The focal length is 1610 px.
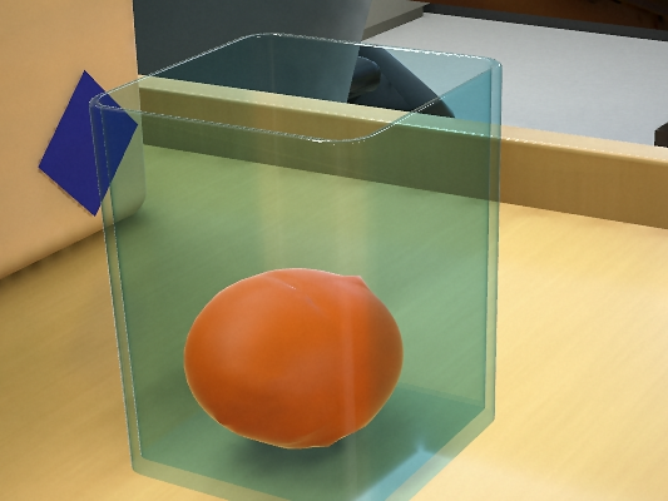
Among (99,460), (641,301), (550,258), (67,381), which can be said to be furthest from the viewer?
(550,258)

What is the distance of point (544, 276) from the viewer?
1.334 feet

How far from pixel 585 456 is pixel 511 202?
0.148 metres

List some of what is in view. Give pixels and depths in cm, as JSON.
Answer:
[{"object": "translucent green container", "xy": [318, 382], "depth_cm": 28.6}]

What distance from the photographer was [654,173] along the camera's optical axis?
43.1 centimetres

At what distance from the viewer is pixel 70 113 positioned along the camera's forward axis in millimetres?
420

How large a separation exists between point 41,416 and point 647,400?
0.423 feet

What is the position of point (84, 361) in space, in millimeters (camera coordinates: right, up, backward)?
(-57, -25, -370)

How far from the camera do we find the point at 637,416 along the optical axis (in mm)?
335

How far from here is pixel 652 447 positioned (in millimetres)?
322

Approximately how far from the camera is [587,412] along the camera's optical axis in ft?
1.106

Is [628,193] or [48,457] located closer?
[48,457]

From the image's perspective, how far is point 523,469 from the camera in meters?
0.316

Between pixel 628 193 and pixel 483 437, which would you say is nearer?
pixel 483 437

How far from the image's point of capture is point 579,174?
0.443m

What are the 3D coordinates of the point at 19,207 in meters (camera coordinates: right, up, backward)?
(-0.080, 0.011, -0.411)

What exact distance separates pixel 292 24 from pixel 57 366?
0.715 m

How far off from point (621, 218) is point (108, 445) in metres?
0.173
